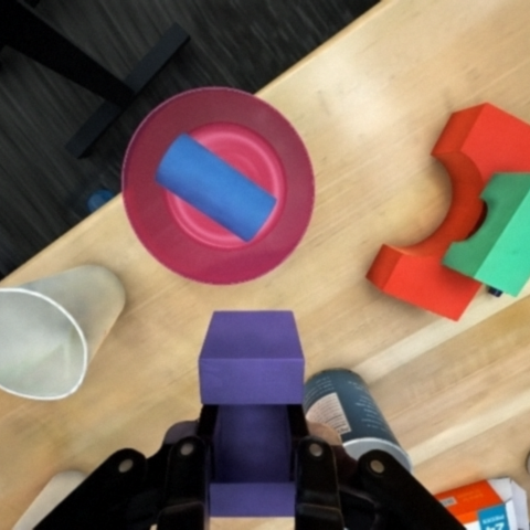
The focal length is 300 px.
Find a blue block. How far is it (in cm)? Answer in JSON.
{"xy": [243, 211], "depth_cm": 19.7}
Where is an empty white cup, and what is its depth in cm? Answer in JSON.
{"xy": [53, 332], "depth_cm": 25.1}
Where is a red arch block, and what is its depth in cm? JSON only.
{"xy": [476, 129], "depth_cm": 21.2}
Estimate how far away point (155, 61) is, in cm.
101.7
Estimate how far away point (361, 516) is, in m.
0.09
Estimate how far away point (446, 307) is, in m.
0.25
